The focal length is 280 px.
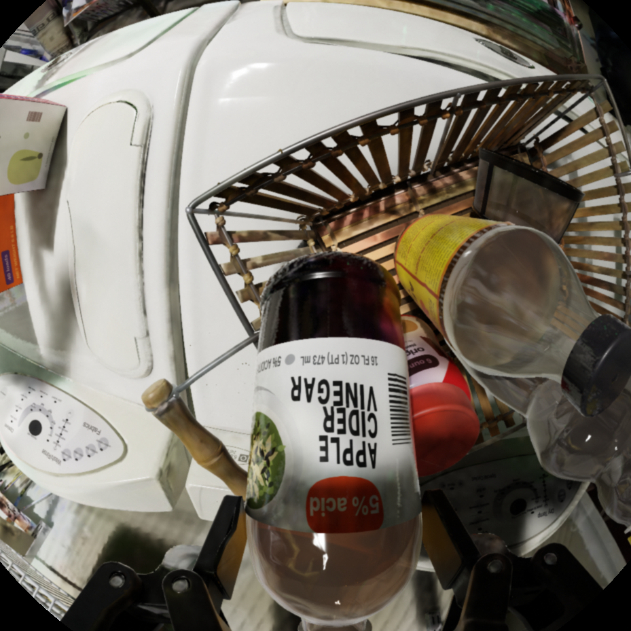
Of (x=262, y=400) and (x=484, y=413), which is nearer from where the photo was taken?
(x=262, y=400)

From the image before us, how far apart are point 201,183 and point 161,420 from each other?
19.6 centimetres

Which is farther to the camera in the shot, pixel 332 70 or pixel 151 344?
pixel 151 344

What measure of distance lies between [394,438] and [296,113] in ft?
0.782

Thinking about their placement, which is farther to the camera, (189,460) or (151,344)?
(189,460)

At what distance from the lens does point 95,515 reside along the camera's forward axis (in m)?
0.399

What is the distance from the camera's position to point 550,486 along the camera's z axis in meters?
0.257

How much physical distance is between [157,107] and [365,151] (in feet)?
0.664

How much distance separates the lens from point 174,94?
17.9cm

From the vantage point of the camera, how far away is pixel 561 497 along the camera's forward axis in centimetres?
24.3

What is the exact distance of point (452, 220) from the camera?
0.139 metres

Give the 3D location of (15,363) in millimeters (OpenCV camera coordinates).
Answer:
(-556, 97, 297)

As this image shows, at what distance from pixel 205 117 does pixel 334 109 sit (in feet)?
0.375

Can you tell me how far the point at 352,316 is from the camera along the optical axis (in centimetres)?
9.9

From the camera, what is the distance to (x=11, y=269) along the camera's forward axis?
0.227 metres

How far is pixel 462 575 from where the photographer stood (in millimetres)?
50

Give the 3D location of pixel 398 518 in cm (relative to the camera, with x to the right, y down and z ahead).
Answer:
(2.6, 6.4, 6.9)
